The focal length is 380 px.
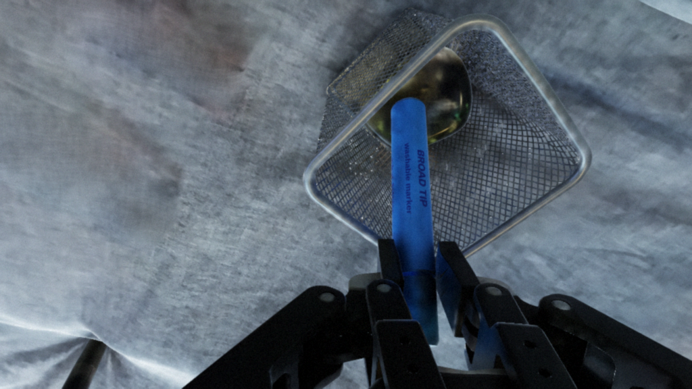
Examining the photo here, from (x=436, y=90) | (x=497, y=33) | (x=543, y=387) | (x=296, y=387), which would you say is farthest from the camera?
(x=436, y=90)

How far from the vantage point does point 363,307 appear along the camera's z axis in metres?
0.120

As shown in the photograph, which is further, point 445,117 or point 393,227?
point 445,117

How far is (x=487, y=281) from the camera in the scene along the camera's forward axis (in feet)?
0.451

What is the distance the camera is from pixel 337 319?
4.52 inches

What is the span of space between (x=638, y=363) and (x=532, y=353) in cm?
3.0

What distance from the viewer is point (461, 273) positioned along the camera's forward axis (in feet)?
0.447

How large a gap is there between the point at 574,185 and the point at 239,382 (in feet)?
0.523

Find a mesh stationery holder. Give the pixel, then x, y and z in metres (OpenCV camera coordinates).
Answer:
(429, 50), at (0.028, -0.049, 0.129)

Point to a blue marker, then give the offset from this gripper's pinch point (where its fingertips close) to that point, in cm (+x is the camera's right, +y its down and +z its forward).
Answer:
[407, 144], offset (0.0, -5.4, 1.6)

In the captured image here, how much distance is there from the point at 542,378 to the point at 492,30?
0.105 meters

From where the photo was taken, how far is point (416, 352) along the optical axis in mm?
87

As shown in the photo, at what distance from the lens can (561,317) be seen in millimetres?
109

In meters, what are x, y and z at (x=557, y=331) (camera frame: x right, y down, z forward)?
(0.063, 0.041, 0.111)

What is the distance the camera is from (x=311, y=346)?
4.94 inches

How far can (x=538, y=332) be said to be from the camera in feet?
0.312

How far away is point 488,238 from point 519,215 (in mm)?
18

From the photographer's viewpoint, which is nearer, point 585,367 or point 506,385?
point 506,385

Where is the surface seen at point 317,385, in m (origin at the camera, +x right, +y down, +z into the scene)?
(-0.009, 0.057, 0.112)
